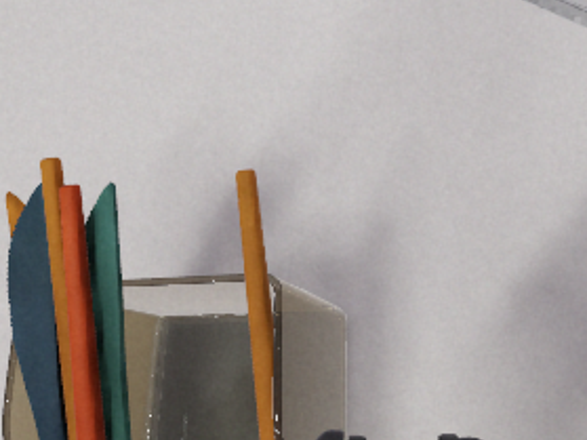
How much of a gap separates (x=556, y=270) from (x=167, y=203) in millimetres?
155

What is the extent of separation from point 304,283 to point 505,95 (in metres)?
0.10

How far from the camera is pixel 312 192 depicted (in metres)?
0.23

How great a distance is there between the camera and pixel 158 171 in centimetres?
25.8

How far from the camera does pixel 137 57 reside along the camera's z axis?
27.6cm

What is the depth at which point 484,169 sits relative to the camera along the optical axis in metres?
0.21

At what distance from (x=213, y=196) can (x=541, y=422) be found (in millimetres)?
145

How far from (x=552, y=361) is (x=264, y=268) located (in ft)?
0.34

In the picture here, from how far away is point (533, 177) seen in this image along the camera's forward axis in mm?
200

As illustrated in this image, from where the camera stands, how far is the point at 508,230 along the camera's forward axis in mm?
200

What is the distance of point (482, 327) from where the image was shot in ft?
0.65

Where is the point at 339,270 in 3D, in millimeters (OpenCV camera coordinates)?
(19, 17, 220)

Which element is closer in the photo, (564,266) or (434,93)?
(564,266)

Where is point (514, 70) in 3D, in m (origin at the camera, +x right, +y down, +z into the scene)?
(0.086, -0.058, 0.210)

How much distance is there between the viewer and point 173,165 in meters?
0.26
